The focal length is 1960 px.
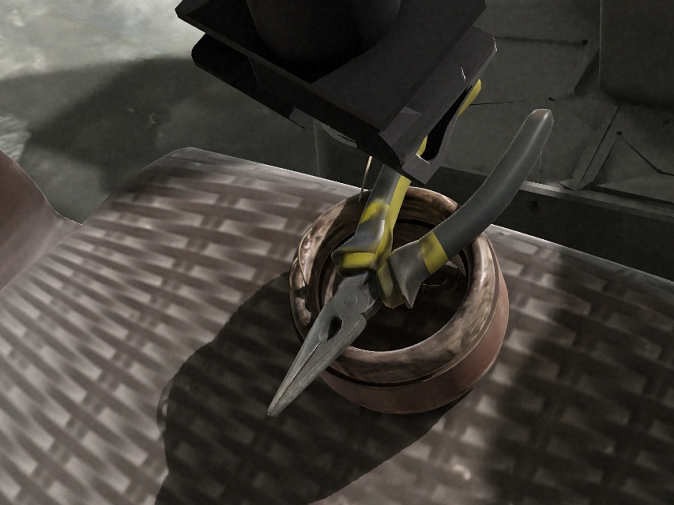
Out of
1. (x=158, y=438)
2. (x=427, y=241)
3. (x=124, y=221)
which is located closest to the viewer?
(x=427, y=241)

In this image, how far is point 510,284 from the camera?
96.8 cm

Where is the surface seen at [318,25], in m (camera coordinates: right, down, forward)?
(-0.007, -0.083, 0.711)

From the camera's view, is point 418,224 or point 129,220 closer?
point 418,224

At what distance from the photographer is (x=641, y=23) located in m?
1.201

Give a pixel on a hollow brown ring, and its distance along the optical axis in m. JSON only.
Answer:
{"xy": [476, 322], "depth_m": 0.897}

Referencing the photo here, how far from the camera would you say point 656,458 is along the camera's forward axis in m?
0.898

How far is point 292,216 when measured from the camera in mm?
1015

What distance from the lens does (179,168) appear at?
1048 millimetres

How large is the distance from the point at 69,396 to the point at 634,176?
0.398m

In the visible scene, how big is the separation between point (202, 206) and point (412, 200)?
5.67 inches

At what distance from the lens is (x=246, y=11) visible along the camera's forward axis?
29.60 inches

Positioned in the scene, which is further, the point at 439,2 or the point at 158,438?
the point at 158,438

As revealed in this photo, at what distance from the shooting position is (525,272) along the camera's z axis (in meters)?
0.972

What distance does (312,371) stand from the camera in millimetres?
890

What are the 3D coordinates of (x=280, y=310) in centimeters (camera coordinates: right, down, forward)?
(-2.9, 2.9, 98.6)

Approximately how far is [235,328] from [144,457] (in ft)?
0.267

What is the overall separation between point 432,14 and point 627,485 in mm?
272
